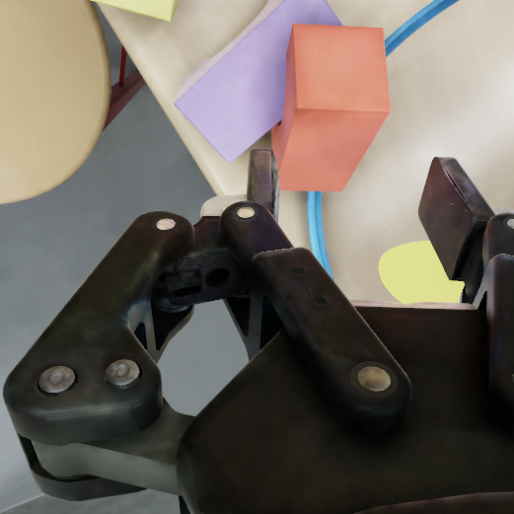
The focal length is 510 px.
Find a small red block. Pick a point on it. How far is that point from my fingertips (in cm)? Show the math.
Where the fingertips would meet: at (347, 174), depth ≈ 16.6 cm
Small red block: at (341, 84), depth ≈ 19.3 cm
Forward = object depth − fingertip depth = 19.3 − 16.6 = 2.7 cm
Right of the fingertips ≈ 0.2 cm
Down from the fingertips ≈ -4.0 cm
Distance = √(forward² + right² + down²) = √(2.7² + 0.2² + (-4.0)²) = 4.8 cm
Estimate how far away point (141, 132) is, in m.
1.267
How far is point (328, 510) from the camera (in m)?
0.068
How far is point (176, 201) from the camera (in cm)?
137.7
